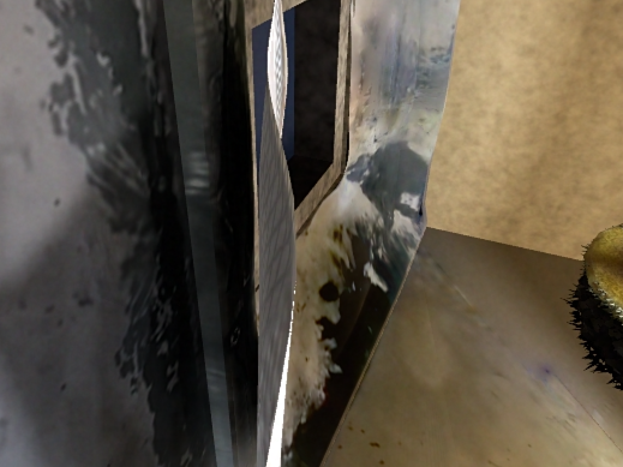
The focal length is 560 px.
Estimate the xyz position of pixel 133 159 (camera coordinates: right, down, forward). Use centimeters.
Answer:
(-3.2, -1.3, 9.9)

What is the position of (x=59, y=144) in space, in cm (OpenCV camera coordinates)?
(-3.7, -1.3, 8.1)

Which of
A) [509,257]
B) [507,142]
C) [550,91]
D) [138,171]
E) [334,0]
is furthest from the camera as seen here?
[509,257]

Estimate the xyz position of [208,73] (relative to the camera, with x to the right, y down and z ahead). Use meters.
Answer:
(-0.019, -0.030, 0.104)

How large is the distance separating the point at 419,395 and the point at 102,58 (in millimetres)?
290

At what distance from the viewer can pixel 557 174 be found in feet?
1.359

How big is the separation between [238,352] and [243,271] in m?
0.024

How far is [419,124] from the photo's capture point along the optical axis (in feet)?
1.354

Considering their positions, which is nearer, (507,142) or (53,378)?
(53,378)

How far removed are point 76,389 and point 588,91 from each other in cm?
38.0

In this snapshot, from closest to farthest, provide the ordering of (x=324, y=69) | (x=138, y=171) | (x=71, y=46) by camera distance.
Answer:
(x=71, y=46), (x=138, y=171), (x=324, y=69)

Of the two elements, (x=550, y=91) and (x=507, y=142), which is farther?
(x=507, y=142)

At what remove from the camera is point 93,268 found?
9.5cm

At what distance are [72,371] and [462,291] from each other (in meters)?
0.348

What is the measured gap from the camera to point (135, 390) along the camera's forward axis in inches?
4.64

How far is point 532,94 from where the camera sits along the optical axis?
39.0cm

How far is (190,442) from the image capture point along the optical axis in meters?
0.151

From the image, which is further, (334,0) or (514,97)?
(514,97)

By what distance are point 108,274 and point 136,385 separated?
3.1cm

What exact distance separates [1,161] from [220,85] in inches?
1.86

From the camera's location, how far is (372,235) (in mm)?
411

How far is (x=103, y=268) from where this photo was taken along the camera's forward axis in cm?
9.8

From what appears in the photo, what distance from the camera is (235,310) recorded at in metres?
0.142
